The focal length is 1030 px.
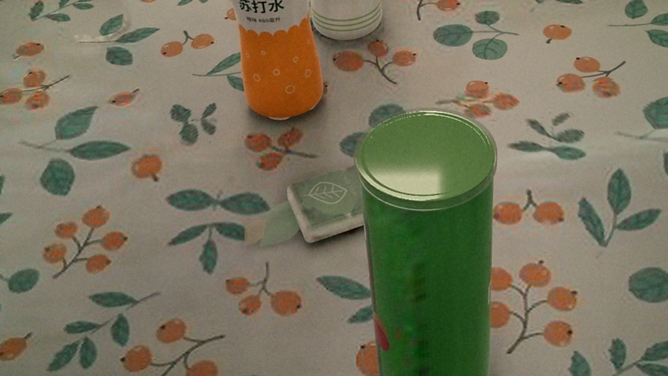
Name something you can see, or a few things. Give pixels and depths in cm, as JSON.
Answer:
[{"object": "orange white drink bottle", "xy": [288, 29], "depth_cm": 78.0}]

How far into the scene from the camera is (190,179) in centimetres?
79.7

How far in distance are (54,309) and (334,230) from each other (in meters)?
0.201

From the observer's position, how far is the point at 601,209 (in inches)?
28.87

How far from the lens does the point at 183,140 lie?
2.731 feet

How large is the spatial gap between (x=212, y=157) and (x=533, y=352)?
1.001 ft

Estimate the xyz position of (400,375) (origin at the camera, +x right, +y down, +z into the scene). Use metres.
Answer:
(0.037, 0.105, 0.576)

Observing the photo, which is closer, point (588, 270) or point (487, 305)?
point (487, 305)

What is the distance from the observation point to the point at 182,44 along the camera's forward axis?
0.935 metres

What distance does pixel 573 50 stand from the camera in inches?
34.47

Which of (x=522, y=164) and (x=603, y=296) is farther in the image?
(x=522, y=164)

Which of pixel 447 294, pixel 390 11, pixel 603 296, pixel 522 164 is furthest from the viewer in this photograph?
pixel 390 11

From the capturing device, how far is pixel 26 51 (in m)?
0.948

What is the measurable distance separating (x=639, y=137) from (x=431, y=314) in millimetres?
331

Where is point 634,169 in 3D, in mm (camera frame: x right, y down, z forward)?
(222, -14, 761)

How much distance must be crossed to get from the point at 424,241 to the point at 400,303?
2.00 inches

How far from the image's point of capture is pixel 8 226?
30.55 inches

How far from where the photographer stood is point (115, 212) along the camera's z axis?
77.6 centimetres
